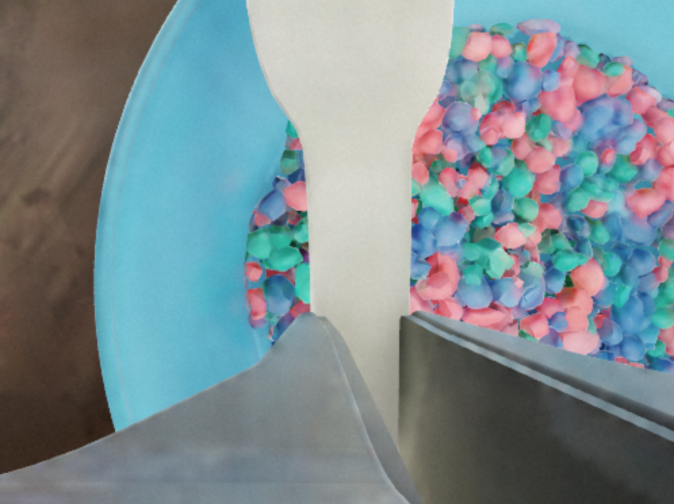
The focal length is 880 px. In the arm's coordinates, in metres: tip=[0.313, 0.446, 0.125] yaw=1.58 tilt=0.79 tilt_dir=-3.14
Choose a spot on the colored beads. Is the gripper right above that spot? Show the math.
Colored beads: at (509, 252)
Spot straight below the gripper: (300, 311)
Error right in the image ≈ 0.049 m
Error up in the image ≈ 0.014 m
Image right, in the arm's axes = (cos(yaw), sin(yaw)) = (cos(1.58), sin(1.58)) = (-0.009, 1.000)
Image up, in the arm's axes = (-sin(yaw), cos(yaw)) = (-1.000, -0.009)
Move = error right × image right + error up × image up = 0.049 × (-0.009, 1.000) + 0.014 × (-1.000, -0.009) = (-0.014, 0.049) m
Goal = tip + move = (0.313, 0.446) + (-0.014, 0.049) = (0.299, 0.495) m
Distance to move = √((-0.014)² + 0.049²) = 0.051 m
Lined up (within 0.02 m)? 0.051 ≥ 0.02, so no
